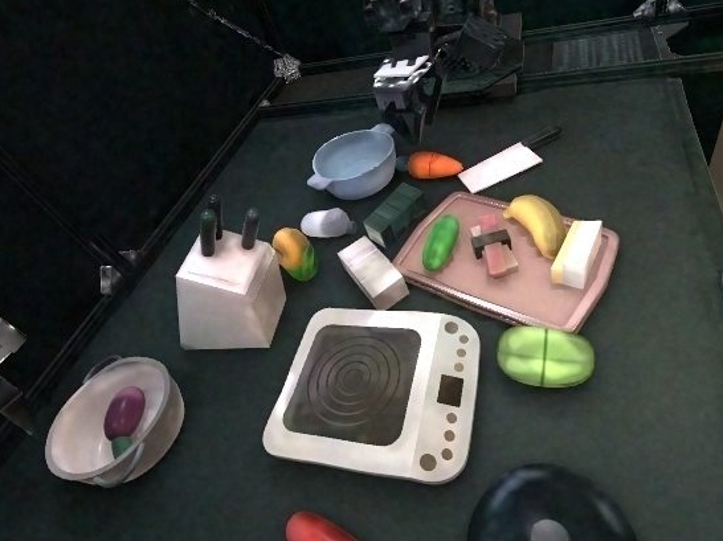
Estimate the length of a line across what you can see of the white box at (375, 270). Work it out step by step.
Actual size ≈ 4.6 cm
Opposite edges: (357, 285), (389, 260)
Apparent size = √((389 − 357)² + (285 − 260)²) = 41 px
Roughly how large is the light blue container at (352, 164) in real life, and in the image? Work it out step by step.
Actual size ≈ 12.6 cm
Opposite edges: (309, 178), (395, 154)
Apparent size = √((395 − 309)² + (178 − 154)²) = 89 px
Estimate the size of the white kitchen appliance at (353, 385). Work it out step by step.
Actual size ≈ 18.0 cm
Opposite edges: (288, 375), (475, 405)
Apparent size = √((475 − 288)² + (405 − 375)²) = 189 px
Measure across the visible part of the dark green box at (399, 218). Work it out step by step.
Actual size ≈ 4.7 cm
Opposite edges: (383, 202), (409, 228)
Apparent size = √((409 − 383)² + (228 − 202)²) = 37 px
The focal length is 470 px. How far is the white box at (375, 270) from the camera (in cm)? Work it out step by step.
Distance from the camera = focal length × actual size / apparent size = 470 × 4.6 / 41 = 52.7 cm
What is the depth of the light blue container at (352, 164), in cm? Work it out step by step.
Distance from the camera = focal length × actual size / apparent size = 470 × 12.6 / 89 = 66.5 cm
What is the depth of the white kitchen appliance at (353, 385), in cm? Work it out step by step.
Distance from the camera = focal length × actual size / apparent size = 470 × 18.0 / 189 = 44.8 cm
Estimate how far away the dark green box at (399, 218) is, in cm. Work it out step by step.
Distance from the camera = focal length × actual size / apparent size = 470 × 4.7 / 37 = 59.7 cm
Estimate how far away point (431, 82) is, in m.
0.789
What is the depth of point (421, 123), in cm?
56.4
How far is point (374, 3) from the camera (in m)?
0.490
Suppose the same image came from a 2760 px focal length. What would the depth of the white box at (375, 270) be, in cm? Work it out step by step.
Distance from the camera = focal length × actual size / apparent size = 2760 × 4.6 / 41 = 309.7 cm
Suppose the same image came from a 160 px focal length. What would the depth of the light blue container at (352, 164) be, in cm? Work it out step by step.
Distance from the camera = focal length × actual size / apparent size = 160 × 12.6 / 89 = 22.7 cm
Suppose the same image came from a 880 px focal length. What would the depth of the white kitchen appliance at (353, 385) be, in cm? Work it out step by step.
Distance from the camera = focal length × actual size / apparent size = 880 × 18.0 / 189 = 83.8 cm
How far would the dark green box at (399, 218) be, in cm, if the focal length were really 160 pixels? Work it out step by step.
Distance from the camera = focal length × actual size / apparent size = 160 × 4.7 / 37 = 20.3 cm
